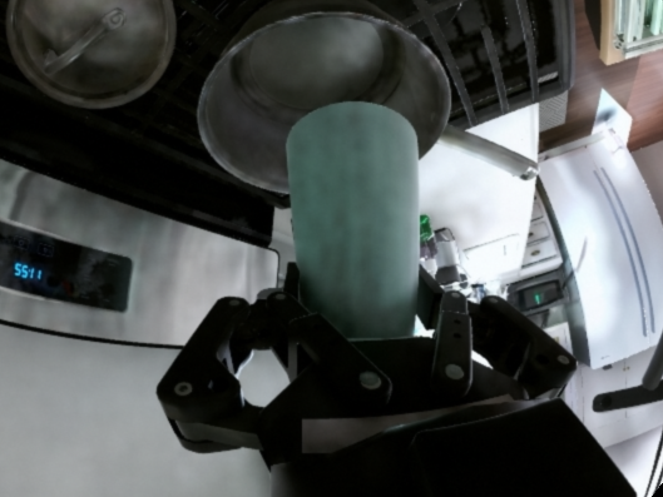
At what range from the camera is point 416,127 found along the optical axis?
0.247 meters

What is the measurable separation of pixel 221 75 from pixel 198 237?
23.3 centimetres

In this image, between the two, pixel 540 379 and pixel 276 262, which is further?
pixel 276 262

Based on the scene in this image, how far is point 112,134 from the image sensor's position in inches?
10.76

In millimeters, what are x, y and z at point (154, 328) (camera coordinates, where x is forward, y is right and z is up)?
(298, -215, -100)

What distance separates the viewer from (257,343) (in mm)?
112

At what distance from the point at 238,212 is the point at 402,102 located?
1.046ft

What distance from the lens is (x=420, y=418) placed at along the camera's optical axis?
6.3 centimetres

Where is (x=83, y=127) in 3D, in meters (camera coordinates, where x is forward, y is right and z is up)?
(0.249, -0.318, 0.155)

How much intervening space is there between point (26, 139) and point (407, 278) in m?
0.423

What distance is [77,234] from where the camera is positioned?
0.230 m

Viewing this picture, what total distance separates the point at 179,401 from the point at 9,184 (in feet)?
1.090

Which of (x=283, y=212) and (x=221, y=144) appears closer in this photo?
(x=221, y=144)

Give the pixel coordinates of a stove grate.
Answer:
(568, 54)

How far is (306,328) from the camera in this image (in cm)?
9.0

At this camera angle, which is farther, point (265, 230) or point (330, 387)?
point (265, 230)

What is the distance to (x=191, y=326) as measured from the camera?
341 mm

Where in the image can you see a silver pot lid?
[78,34]

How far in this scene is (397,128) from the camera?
149mm
